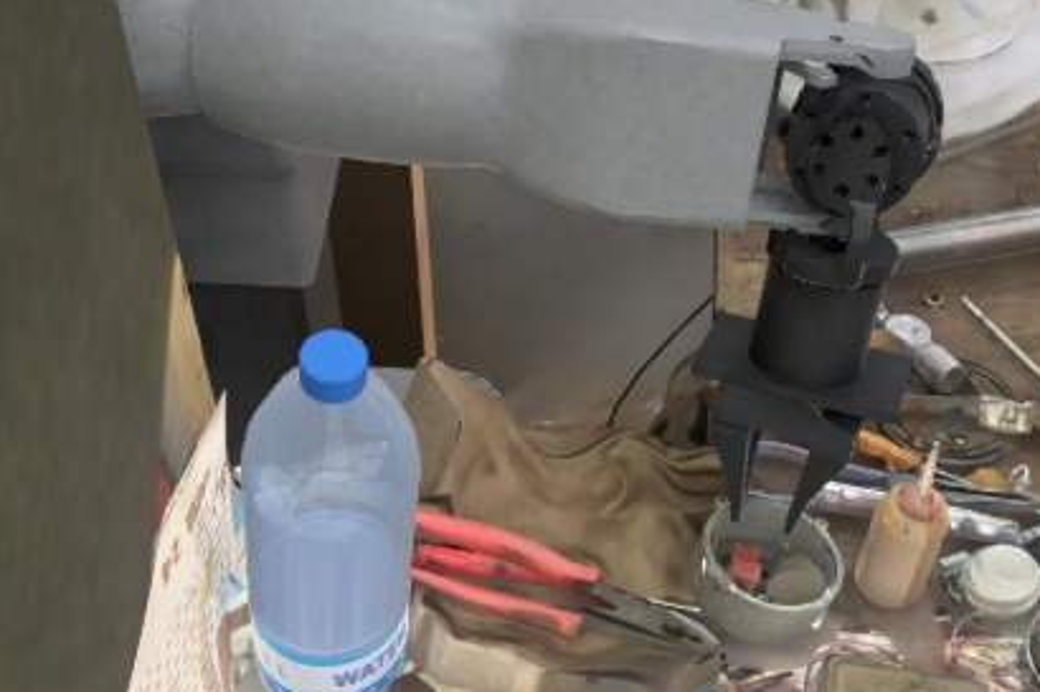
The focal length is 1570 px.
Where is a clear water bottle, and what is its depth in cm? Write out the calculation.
Location: (341, 609)
Edges: (244, 541), (412, 541)
Apparent size = 412 − 244 = 168 px
Real size ≈ 8.2 cm
Depth = focal length × real size ÷ apparent size = 1570 × 8.2 ÷ 168 = 76.6 cm
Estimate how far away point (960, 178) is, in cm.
112.7
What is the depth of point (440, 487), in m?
0.961
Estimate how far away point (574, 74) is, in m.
0.711
